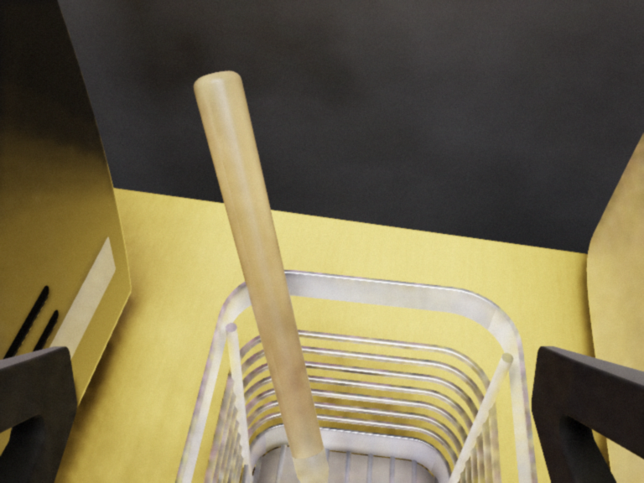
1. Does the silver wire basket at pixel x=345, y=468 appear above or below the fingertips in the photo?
below
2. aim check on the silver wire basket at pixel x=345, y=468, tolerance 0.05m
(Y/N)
N
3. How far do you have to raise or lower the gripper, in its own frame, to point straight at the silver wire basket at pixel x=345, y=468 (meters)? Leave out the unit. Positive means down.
0.092
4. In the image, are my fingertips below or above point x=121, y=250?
below
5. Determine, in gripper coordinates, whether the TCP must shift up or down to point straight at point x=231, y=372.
down
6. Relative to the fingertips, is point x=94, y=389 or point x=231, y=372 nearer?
point x=231, y=372
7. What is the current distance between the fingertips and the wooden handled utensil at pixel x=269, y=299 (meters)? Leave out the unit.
0.040
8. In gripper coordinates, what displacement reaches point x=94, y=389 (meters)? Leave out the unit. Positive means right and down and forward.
-0.088, 0.081, 0.120
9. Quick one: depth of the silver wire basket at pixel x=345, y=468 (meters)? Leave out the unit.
0.244
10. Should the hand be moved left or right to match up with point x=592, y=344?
right
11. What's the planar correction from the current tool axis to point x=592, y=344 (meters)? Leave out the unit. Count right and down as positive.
0.122, 0.075
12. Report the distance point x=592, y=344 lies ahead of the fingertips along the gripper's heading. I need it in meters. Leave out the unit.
0.147
